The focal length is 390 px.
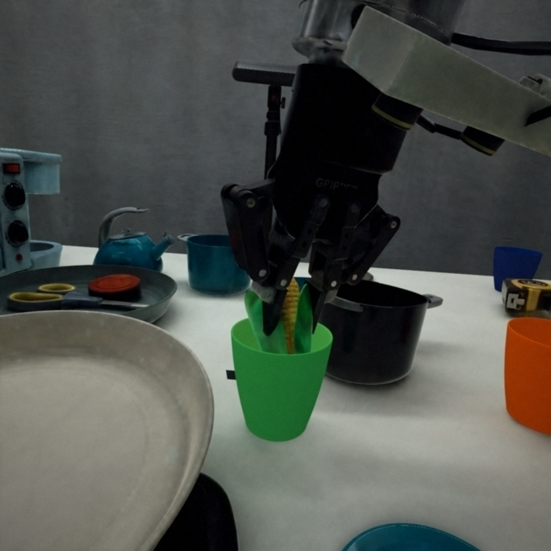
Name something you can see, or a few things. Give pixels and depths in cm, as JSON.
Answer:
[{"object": "red patty toy", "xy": [115, 288], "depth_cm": 55.3}, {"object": "scissors", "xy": [40, 301], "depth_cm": 51.1}, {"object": "teal kettle", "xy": [127, 255], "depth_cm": 65.9}, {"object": "green cup", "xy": [283, 400], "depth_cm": 27.7}]

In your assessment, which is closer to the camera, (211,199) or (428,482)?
(428,482)

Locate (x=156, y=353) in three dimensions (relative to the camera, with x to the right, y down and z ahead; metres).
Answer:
(-0.088, 0.058, 0.290)

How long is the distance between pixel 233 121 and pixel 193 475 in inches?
42.36

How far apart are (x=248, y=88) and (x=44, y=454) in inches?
41.91

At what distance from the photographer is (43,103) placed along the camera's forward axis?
1.14 metres

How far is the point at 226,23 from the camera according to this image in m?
1.05

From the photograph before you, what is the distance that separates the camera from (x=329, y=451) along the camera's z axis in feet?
0.96

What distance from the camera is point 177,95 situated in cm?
110.8

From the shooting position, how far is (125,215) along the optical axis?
3.960 feet

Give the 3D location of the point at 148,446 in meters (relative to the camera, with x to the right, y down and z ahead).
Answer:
(-0.074, 0.100, 0.230)

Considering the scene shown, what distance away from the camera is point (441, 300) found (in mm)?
487

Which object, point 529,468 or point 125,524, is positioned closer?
point 125,524

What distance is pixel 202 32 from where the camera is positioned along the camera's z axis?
1061 millimetres

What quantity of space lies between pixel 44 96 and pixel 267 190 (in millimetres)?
1213

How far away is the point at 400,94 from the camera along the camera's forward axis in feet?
0.47

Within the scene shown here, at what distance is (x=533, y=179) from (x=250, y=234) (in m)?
1.15

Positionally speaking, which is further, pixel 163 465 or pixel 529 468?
pixel 529 468
